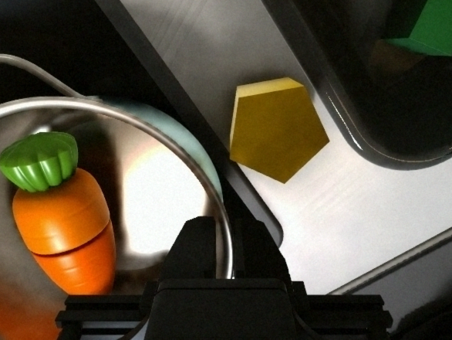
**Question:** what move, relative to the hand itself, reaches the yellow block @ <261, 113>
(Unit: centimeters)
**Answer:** 1.4 right, 5.2 up and 0.8 forward

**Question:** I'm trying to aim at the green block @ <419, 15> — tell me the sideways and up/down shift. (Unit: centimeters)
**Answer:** 10.0 right and 8.4 up

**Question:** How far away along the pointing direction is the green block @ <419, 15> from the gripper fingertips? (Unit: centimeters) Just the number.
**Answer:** 7.2

